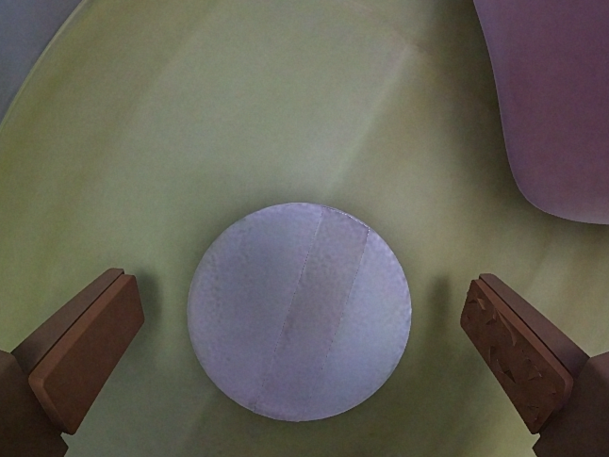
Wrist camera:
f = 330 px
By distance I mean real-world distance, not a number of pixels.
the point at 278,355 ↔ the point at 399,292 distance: 3 centimeters
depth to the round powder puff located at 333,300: 7 centimeters
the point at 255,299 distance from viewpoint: 8 centimeters
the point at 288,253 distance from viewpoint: 8 centimeters
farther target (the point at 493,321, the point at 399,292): the point at 399,292
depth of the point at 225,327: 7 centimeters
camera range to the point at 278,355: 7 centimeters
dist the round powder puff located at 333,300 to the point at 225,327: 3 centimeters
